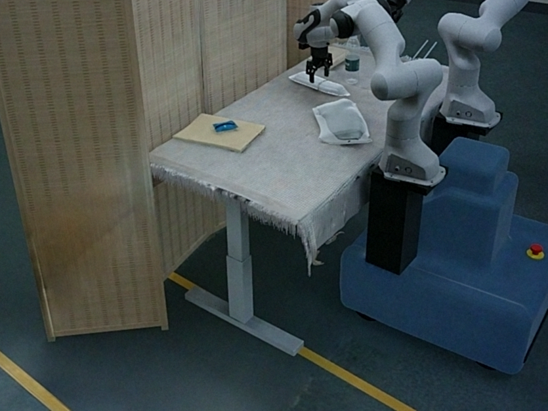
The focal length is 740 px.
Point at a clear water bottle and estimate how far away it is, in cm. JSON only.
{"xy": [354, 78], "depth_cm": 321.2}
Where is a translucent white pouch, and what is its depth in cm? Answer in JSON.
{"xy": [334, 119], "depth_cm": 281.6}
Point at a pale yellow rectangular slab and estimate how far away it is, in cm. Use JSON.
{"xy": [203, 129], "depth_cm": 290.1}
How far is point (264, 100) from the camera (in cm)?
313.4
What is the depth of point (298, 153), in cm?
272.8
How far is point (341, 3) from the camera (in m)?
2.621
